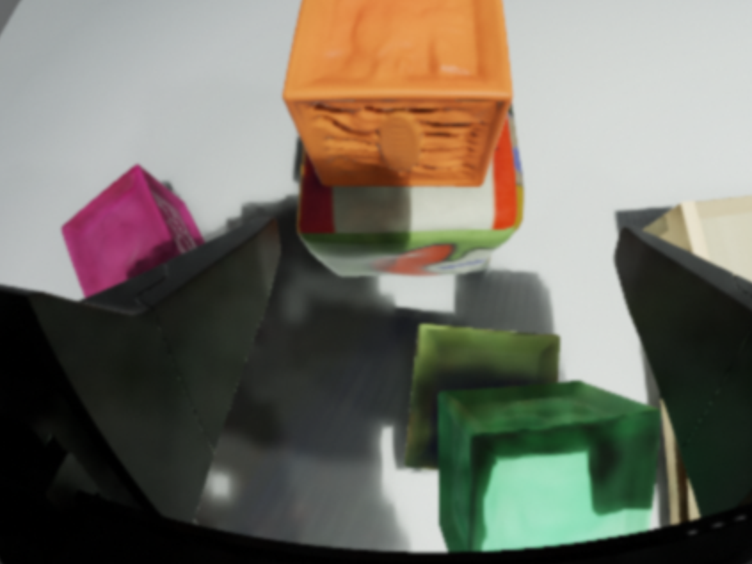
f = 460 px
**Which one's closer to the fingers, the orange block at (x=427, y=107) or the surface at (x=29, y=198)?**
orange block at (x=427, y=107)

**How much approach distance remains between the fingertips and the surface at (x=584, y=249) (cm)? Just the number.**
10.0

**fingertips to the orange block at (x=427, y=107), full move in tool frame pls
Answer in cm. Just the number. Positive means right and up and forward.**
(-0.6, +3.2, +0.9)

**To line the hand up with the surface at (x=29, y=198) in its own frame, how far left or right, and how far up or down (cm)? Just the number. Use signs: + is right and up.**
(-27.8, -3.6)

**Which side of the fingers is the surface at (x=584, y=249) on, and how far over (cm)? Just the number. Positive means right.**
+7.6

